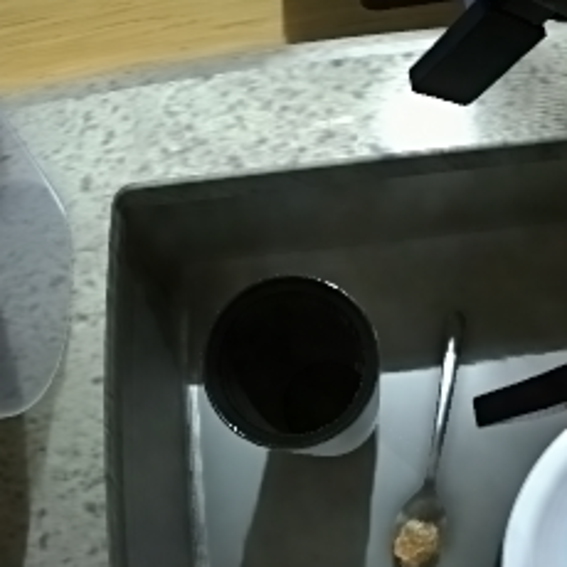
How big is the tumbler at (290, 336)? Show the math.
True size ≈ 7.9 cm
Opposite edges: (290, 273), (290, 450)
Size in pixels = 450 − 273 = 177 px
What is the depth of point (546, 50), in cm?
36.8
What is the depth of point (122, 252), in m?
0.355
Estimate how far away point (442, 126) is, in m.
0.351
